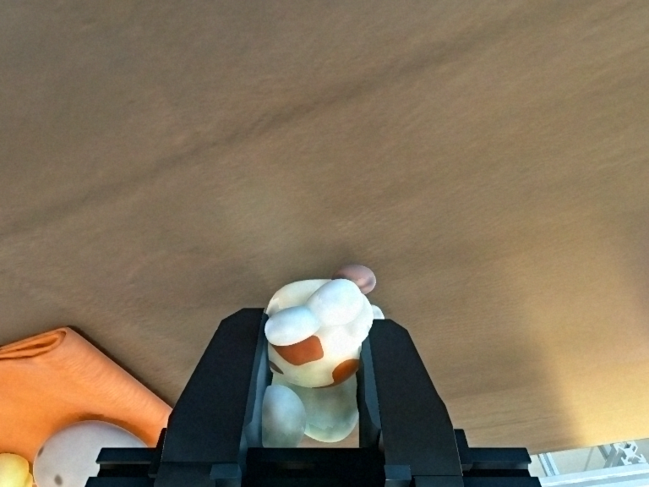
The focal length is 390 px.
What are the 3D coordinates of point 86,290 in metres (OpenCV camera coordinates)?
(-0.097, 0.019, 0.160)

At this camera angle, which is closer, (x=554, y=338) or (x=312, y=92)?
(x=312, y=92)

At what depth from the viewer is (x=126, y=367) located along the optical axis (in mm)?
196

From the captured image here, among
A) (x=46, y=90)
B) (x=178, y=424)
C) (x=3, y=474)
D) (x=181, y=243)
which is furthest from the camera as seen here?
(x=3, y=474)

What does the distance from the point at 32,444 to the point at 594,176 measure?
0.294 meters

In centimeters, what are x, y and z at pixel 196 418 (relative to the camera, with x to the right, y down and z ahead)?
(-2.9, 3.9, 8.8)

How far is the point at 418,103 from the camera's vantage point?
11.4 cm

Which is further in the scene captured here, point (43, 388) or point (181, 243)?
point (43, 388)

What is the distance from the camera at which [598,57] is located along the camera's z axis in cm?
10.8

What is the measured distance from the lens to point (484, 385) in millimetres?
220

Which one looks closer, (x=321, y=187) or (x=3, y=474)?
(x=321, y=187)

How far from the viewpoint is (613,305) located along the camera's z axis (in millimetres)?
179

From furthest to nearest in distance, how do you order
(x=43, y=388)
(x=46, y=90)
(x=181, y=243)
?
(x=43, y=388), (x=181, y=243), (x=46, y=90)

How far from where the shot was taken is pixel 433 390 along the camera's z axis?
96mm

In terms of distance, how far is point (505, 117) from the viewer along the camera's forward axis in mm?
118

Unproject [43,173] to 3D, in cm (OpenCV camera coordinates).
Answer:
(-8.9, -2.2, 12.5)

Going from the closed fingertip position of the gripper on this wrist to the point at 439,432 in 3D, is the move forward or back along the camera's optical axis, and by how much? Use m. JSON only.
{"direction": "back", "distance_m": 0.040}

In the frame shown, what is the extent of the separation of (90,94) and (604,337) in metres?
0.238

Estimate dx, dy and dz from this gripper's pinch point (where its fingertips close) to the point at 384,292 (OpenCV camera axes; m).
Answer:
(0.029, -0.008, 0.041)

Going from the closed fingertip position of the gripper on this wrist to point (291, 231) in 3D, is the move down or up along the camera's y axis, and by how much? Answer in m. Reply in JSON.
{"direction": "up", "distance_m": 0.033}

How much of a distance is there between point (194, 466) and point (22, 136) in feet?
0.347

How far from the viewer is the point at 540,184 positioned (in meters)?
0.134

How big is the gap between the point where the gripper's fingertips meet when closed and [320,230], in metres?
0.038

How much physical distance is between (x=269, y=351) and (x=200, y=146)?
0.214ft

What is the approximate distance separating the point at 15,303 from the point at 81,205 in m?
0.067

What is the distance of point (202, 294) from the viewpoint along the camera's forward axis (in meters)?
0.164

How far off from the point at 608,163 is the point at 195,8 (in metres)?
0.134
